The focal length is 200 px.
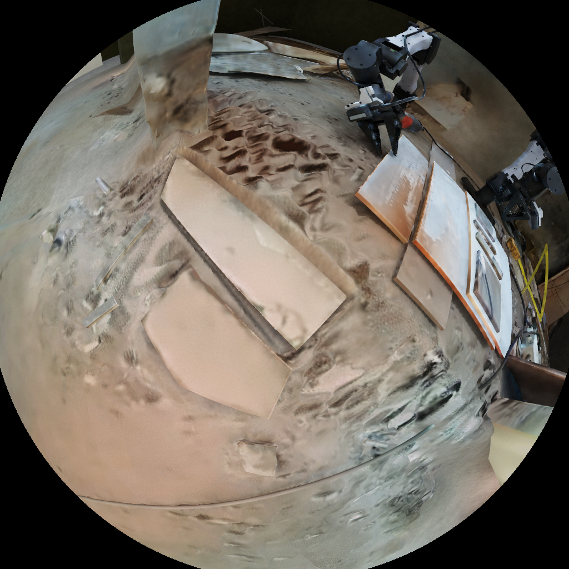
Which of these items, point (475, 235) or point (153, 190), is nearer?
point (153, 190)

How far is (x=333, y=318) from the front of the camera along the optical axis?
0.245 metres

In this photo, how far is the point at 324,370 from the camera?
273 mm

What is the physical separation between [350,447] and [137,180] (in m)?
0.615

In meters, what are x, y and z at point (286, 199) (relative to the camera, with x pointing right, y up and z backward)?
(0.002, 0.104, -0.235)

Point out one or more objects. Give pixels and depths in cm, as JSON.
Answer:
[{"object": "grey jagged sheet", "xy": [257, 60], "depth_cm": 47.7}, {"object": "beige elongated slab", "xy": [243, 237], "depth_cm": 24.6}, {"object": "orange stained rectangular panel", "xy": [405, 178], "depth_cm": 30.5}]

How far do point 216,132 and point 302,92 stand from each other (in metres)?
0.345

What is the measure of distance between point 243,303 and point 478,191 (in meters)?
0.805

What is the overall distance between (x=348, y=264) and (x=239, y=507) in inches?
17.48

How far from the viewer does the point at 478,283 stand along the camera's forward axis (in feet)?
0.764

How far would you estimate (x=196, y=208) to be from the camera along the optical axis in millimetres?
247

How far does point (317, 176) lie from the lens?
263 millimetres

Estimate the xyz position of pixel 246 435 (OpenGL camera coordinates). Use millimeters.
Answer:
(-57, -229, -246)

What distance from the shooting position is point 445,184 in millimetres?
347

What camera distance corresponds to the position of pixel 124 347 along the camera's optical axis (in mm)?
227

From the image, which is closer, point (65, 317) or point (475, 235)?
point (65, 317)

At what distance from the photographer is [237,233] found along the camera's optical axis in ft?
0.807
